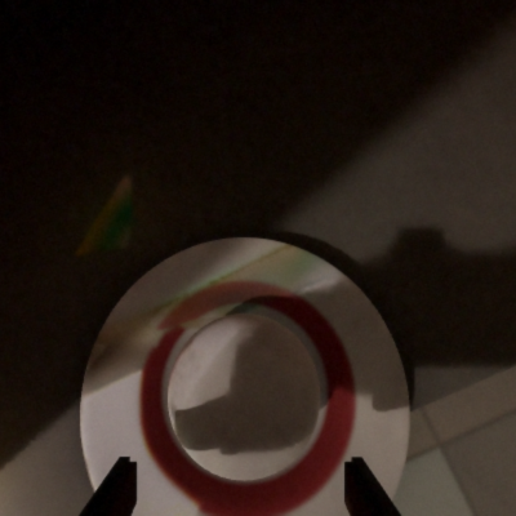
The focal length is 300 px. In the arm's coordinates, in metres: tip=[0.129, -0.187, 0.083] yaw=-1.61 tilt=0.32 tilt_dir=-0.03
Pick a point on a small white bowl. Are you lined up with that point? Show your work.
Small white bowl: pixel (241, 364)
Where the gripper would land: (240, 465)
Offset right in the picture ≈ 0.000 m
Offset up in the picture ≈ 0.040 m
Picture right, in the arm's axes = (cos(yaw), sin(yaw)) = (cos(-1.61), sin(-1.61)) = (-0.039, -0.999)
Picture up, in the arm's axes = (-sin(yaw), cos(yaw)) = (0.999, -0.039)
Move = offset right · picture right + offset up · picture up = 0.000 · (-0.039, -0.999) + 0.040 · (0.999, -0.039) = (0.040, -0.002) m
Goal = tip + move = (0.129, -0.187) + (0.040, -0.002) = (0.169, -0.189) m
Distance to move = √(0.040² + (-0.002)²) = 0.040 m
Lined up (within 0.02 m)? 0.040 ≥ 0.02, so no
